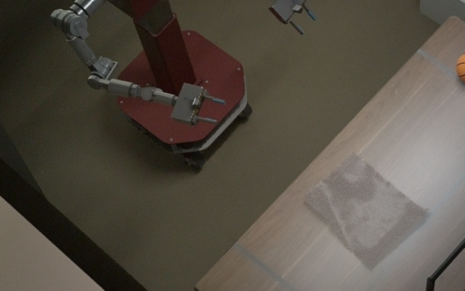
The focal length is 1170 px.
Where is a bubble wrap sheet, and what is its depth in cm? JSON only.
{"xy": [352, 183], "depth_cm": 434.1}
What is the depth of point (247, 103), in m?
5.430
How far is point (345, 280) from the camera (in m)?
4.195
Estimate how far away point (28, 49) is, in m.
5.875
